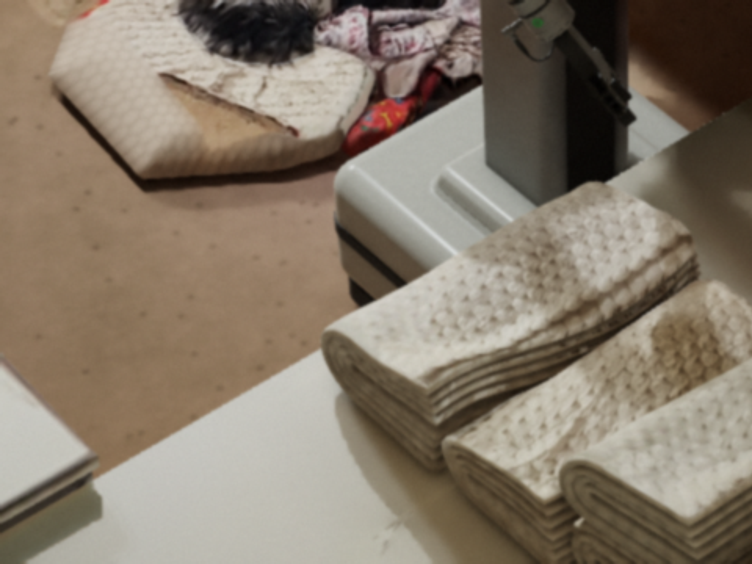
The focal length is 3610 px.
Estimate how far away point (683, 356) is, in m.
4.307
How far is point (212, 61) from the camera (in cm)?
605.4
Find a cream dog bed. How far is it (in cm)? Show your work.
Pixel: (254, 118)
Edges: (59, 89), (377, 89)
Size in pixels = 377 - 59 = 318 px
Real size ≈ 54.3 cm
Depth = focal length * real size / size in pixels = 3610 * 54.3 / 318 = 616.4 cm
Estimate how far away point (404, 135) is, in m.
5.616
